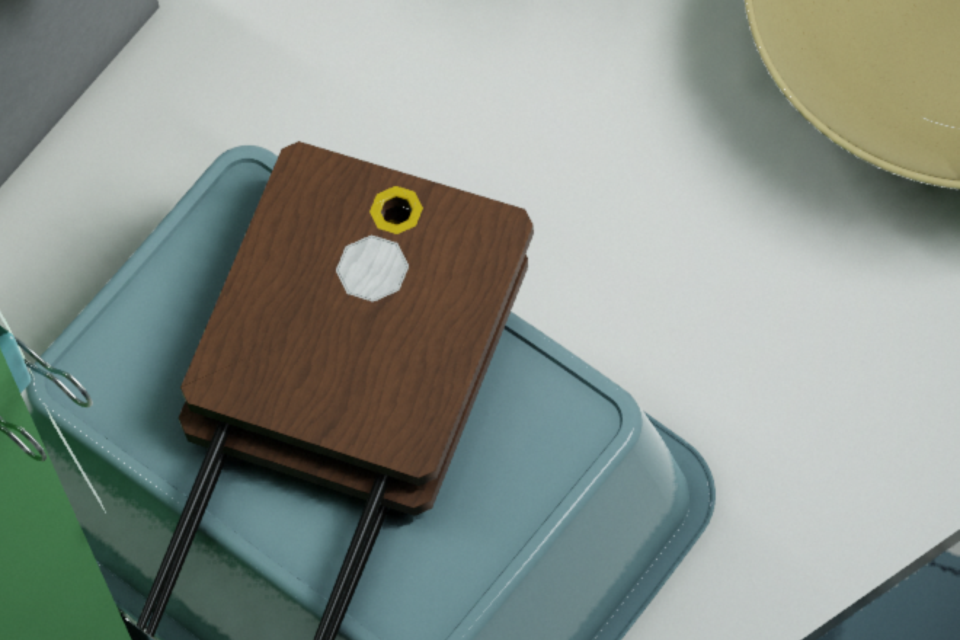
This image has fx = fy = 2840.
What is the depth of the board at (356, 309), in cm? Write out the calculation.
Physical size ≈ 12.2 cm
Edges: (234, 261), (484, 360)
Size in the image = √((484 − 234)² + (360 − 261)²) = 269 px
Depth = focal length × physical size ÷ size in the image = 2840 × 12.2 ÷ 269 = 128.8 cm
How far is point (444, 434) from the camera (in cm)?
122.8
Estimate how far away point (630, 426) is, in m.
1.253
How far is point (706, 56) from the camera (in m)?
1.416
